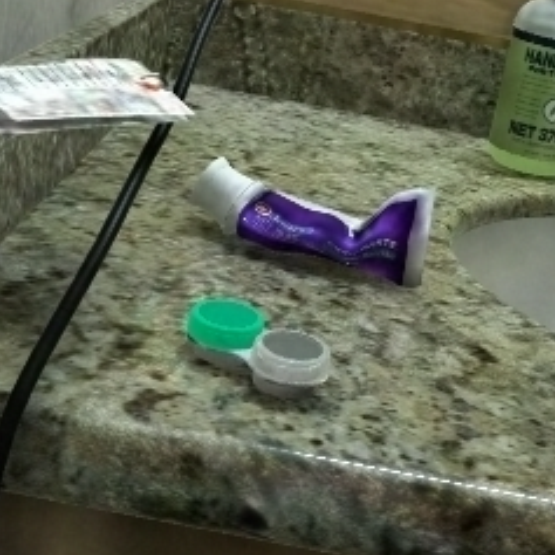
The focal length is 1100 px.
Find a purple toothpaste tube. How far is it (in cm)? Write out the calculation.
Location: (286, 216)
Endpoints: (231, 207), (428, 239)
Span in the image = √((428 − 231)² + (239 − 207)²) = 200 px
Real span ≈ 10.2 cm
Depth = focal length × real span ÷ span in the image = 1100 × 10.2 ÷ 200 = 56.1 cm
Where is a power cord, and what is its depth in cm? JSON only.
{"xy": [19, 401], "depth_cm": 37.7}
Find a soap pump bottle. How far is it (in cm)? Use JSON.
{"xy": [542, 111], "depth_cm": 79.3}
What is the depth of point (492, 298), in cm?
56.3
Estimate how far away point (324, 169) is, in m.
0.737
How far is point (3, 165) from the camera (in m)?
0.502
